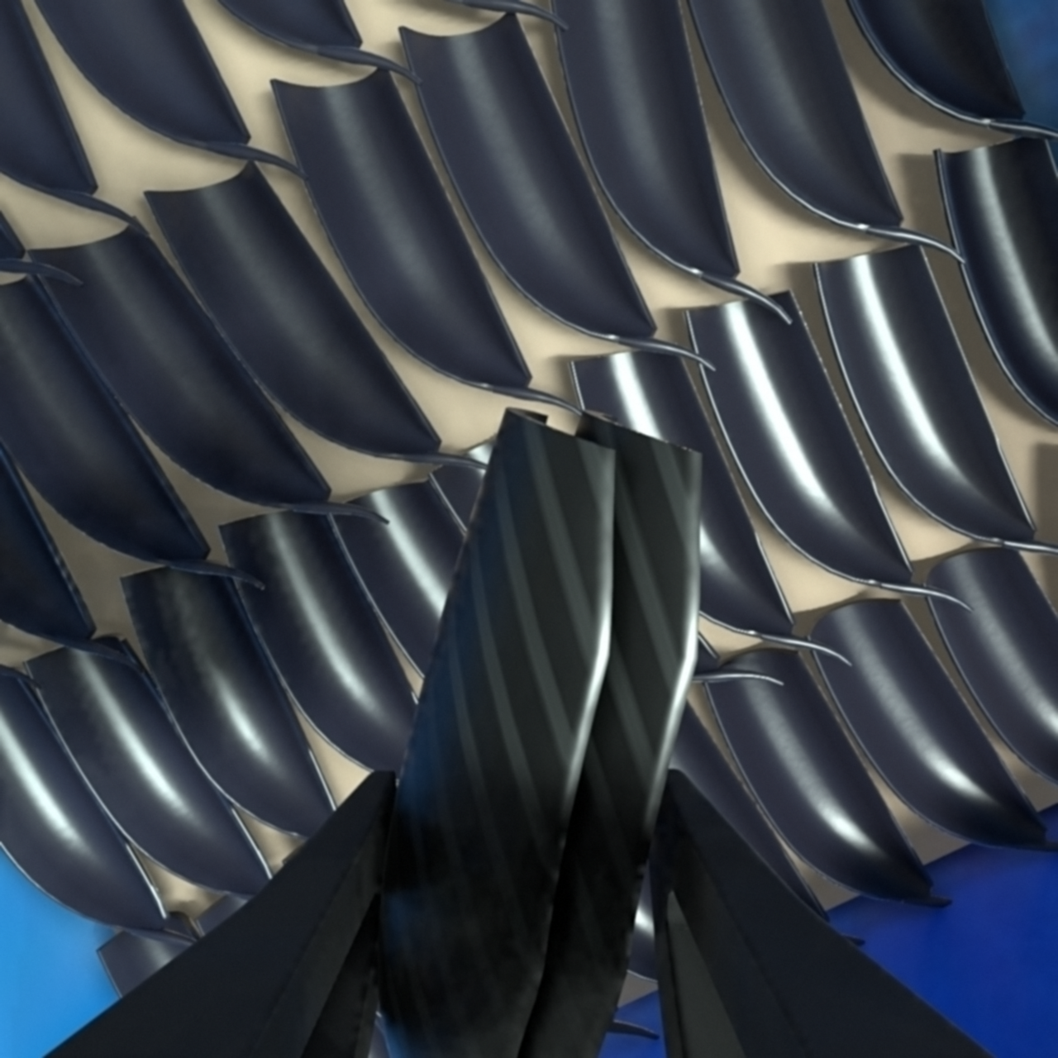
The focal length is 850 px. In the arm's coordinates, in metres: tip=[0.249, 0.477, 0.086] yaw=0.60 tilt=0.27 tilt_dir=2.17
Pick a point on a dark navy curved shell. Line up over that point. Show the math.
Dark navy curved shell: at (819, 504)
Spot straight below the gripper: (527, 557)
Error right in the picture: about 0.087 m
Error up in the picture: about 0.019 m
Picture right, in the arm's axes = (cos(yaw), sin(yaw)) = (cos(0.60), sin(0.60)) = (0.825, 0.565)
Picture up, in the arm's axes = (-sin(yaw), cos(yaw)) = (-0.565, 0.825)
Move = error right * picture right + error up * picture up = 0.087 * (0.825, 0.565) + 0.019 * (-0.565, 0.825) = (0.061, 0.065) m
Target = tip + move = (0.249, 0.477) + (0.061, 0.065) = (0.310, 0.542) m
Distance to move = sqrt(0.061^2 + 0.065^2) = 0.089 m
Lined up before the move (within 0.02 m)? 0.089 >= 0.02, so no
